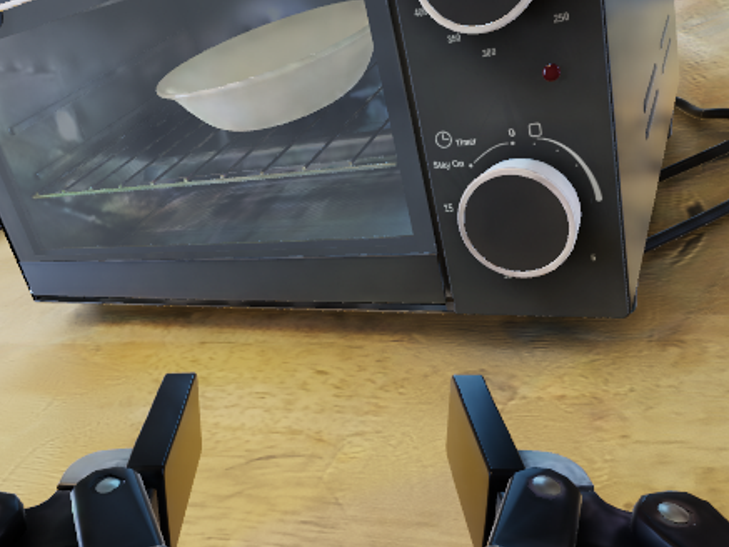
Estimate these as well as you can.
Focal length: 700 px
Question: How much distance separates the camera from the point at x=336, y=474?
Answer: 274 millimetres

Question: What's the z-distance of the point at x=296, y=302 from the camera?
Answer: 345 millimetres

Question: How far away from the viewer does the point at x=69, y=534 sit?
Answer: 109 millimetres

